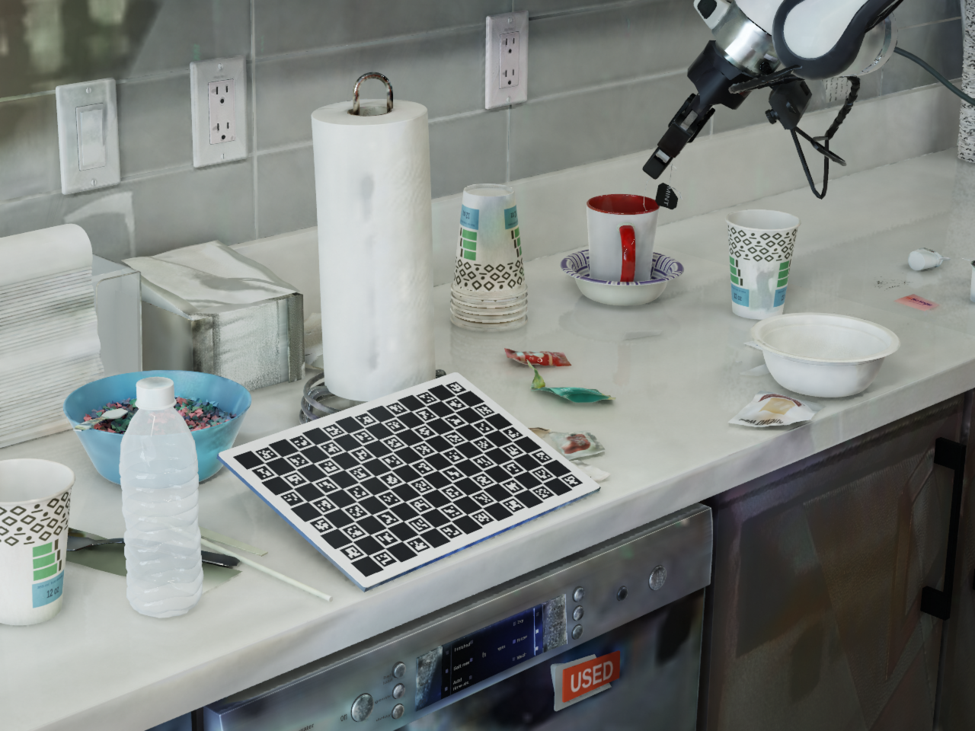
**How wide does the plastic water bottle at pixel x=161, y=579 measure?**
0.06 m.

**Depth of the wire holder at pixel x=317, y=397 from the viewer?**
1.98 m.

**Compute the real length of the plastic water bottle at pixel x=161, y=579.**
0.20 m.

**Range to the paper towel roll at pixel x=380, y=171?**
1.87 m.

